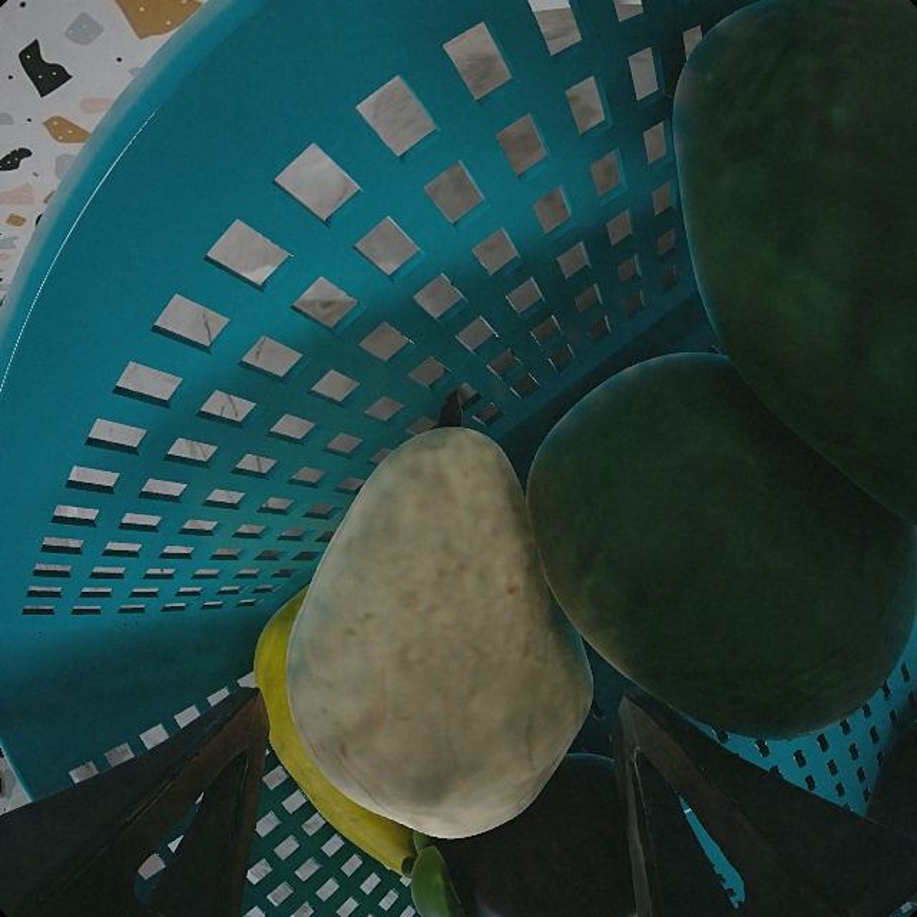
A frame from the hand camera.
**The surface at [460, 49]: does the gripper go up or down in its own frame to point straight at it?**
Up

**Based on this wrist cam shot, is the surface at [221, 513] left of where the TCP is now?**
Yes

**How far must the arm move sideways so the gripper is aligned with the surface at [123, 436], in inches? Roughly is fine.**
6 inches to the left

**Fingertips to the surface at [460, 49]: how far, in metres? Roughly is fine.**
0.23 metres

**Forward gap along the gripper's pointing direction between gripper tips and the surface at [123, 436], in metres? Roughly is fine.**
0.11 metres

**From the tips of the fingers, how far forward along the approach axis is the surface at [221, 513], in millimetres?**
5 millimetres

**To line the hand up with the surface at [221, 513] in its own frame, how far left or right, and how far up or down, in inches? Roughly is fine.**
2 inches to the left and 2 inches up

